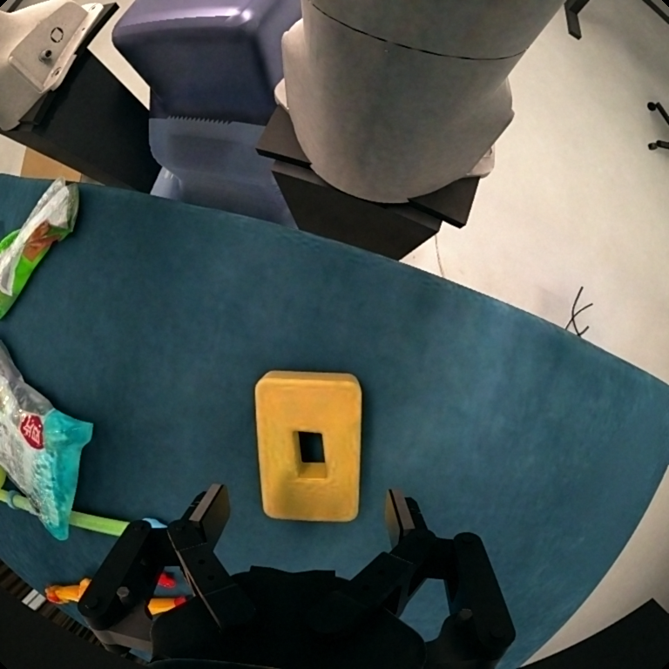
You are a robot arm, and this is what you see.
range to the surface at (590, 389): 23.9 cm
the surface at (380, 525) / the yellow block seen at (332, 486) distance: 8.1 cm
foreground pick, the surface at (165, 501) vs the surface at (461, 556): the surface at (461, 556)
estimated depth of the yellow block seen at (332, 486): 21.5 cm
the surface at (206, 62) range from camera: 24.5 cm
Euclidean the surface at (590, 389)–the surface at (165, 501): 42.0 cm
viewer distance to the surface at (472, 329): 23.5 cm
the surface at (85, 293) depth: 23.3 cm
